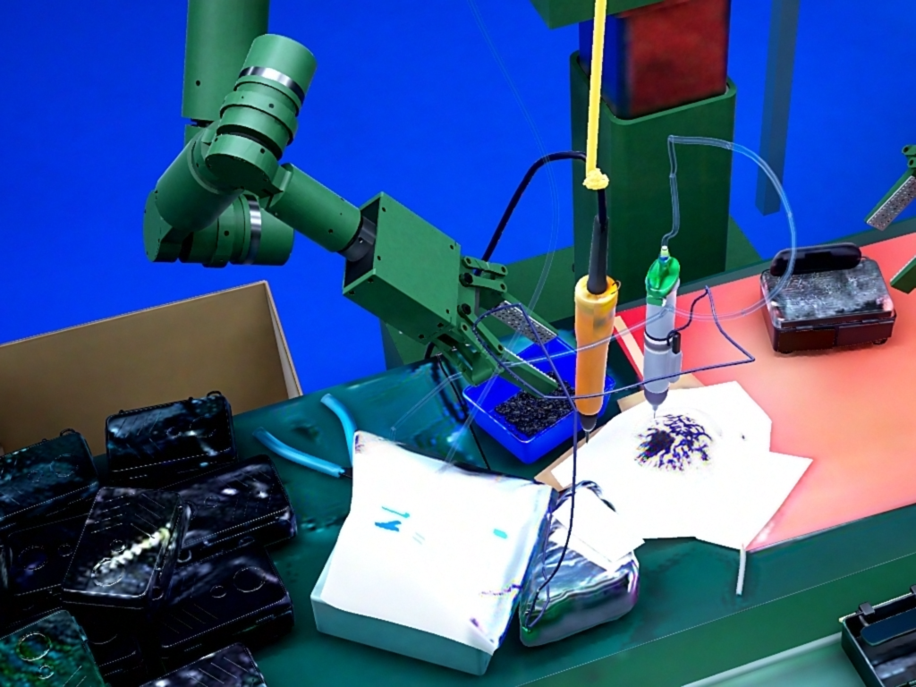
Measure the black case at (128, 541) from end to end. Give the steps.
Actual span ≈ 12.3 cm
Opposite edges: (102, 621), (146, 489)
Span in pixels = √((146 − 102)² + (621 − 489)²) = 139 px
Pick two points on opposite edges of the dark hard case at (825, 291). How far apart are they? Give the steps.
Actual span ≈ 10.4 cm
Opposite edges: (821, 245), (832, 348)
Span in pixels = √((832 − 821)² + (348 − 245)²) = 104 px
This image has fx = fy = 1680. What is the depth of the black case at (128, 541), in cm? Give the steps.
Depth = focal length × actual span ÷ span in pixels = 1680 × 12.3 ÷ 139 = 148.7 cm
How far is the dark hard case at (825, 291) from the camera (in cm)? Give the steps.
Depth = focal length × actual span ÷ span in pixels = 1680 × 10.4 ÷ 104 = 168.0 cm
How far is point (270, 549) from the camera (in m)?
1.55
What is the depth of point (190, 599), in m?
1.46
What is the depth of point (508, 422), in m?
1.63
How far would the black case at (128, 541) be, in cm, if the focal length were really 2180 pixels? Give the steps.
Depth = focal length × actual span ÷ span in pixels = 2180 × 12.3 ÷ 139 = 192.9 cm
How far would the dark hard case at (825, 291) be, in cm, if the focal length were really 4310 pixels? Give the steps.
Depth = focal length × actual span ÷ span in pixels = 4310 × 10.4 ÷ 104 = 431.0 cm
